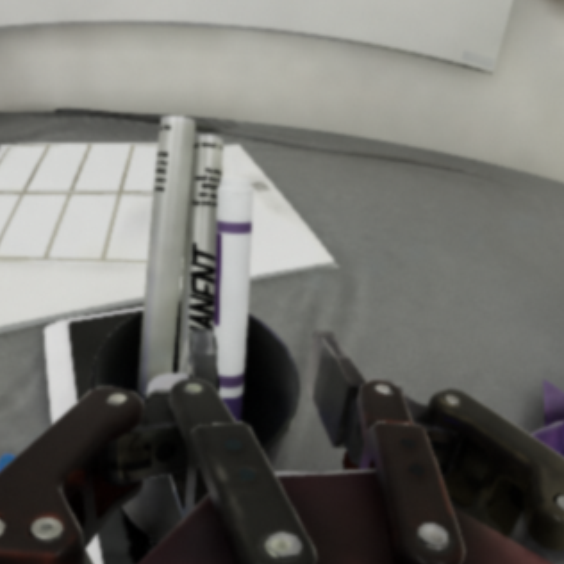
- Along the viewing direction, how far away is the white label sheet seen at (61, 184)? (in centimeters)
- 47.9 cm
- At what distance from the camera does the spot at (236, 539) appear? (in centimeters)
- 7.1 cm
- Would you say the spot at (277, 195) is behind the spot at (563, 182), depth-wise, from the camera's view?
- no
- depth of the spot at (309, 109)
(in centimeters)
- 63.7 cm
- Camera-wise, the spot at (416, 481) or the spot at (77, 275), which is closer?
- the spot at (416, 481)
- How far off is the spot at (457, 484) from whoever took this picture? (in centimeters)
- 12.9 cm
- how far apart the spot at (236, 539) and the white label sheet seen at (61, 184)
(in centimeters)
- 48.3 cm
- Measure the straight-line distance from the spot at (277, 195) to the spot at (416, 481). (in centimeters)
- 44.7 cm
